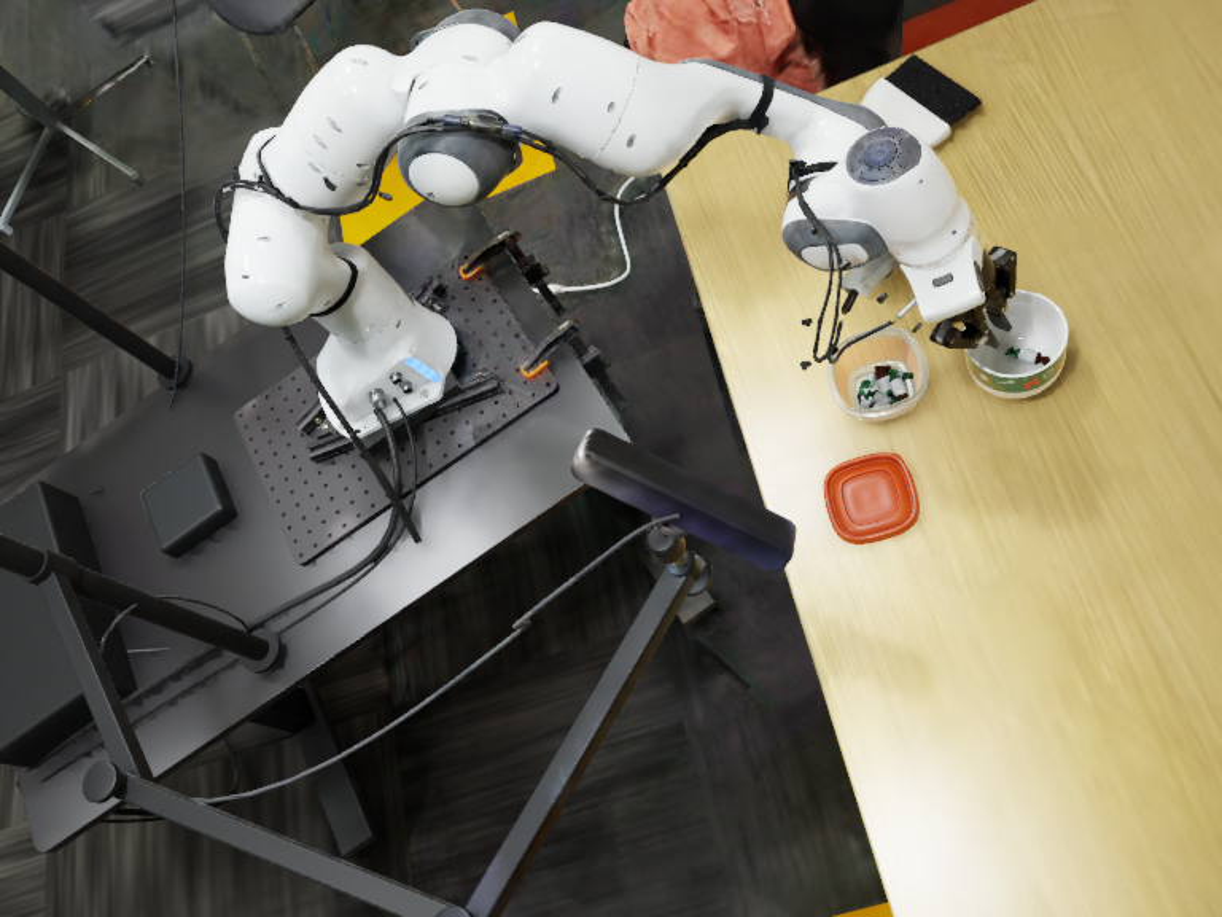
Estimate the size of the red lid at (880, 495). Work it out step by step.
Actual size: about 11.3 cm
Endpoints: (827, 513), (914, 484)
Apparent size = sqrt((914 - 827)^2 + (513 - 484)^2) = 92 px
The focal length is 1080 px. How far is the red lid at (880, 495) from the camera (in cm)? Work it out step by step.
Depth = focal length * actual size / apparent size = 1080 * 11.3 / 92 = 132.7 cm
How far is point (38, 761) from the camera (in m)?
1.573
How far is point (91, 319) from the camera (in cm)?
160.4
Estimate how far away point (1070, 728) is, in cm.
120.4
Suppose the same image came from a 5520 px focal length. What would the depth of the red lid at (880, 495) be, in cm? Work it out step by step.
Depth = focal length * actual size / apparent size = 5520 * 11.3 / 92 = 678.0 cm
